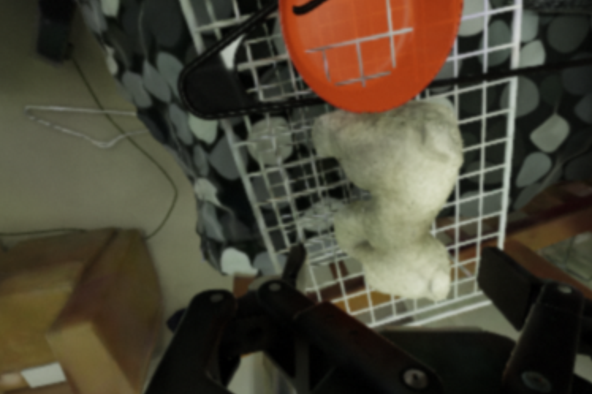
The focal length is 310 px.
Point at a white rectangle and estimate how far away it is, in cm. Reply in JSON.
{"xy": [45, 375], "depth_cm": 109.7}
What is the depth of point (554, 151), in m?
0.68
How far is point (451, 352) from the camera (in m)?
0.08
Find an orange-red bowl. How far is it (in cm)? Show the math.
Location: (432, 3)
Opposite edges: (278, 5), (463, 5)
Size in pixels = 463 − 278 = 185 px
Actual size ≈ 12.0 cm
Depth = focal length × actual size / size in pixels = 310 × 12.0 / 185 = 20.1 cm
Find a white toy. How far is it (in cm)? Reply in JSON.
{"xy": [394, 234], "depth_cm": 23.0}
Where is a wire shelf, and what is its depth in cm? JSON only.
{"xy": [396, 317], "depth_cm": 37.3}
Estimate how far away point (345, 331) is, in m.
0.08
